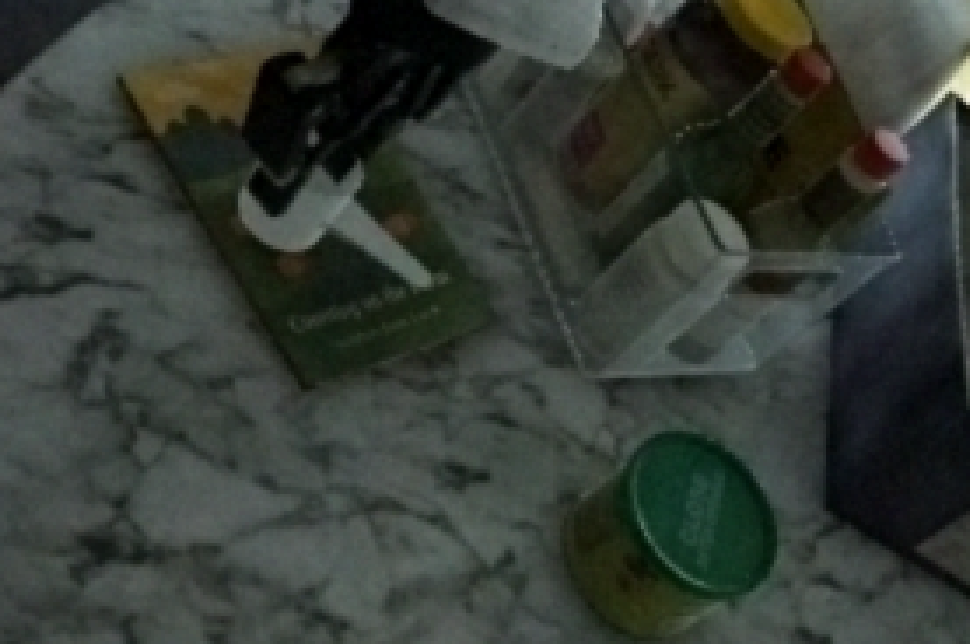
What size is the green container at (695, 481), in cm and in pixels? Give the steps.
Physical size ~ 8.7 cm
Edge pixels: (634, 450), (764, 580)
Size in the image = sqrt((764 - 634)**2 + (580 - 450)**2) = 184 px
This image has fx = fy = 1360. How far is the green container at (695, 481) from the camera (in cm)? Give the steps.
Distance from the camera = focal length * physical size / size in the image = 1360 * 8.7 / 184 = 64.3 cm
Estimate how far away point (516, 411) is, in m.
0.712
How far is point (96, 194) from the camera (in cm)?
64.0
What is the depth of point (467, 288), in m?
0.718
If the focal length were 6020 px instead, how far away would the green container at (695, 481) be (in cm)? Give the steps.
Distance from the camera = focal length * physical size / size in the image = 6020 * 8.7 / 184 = 284.6 cm
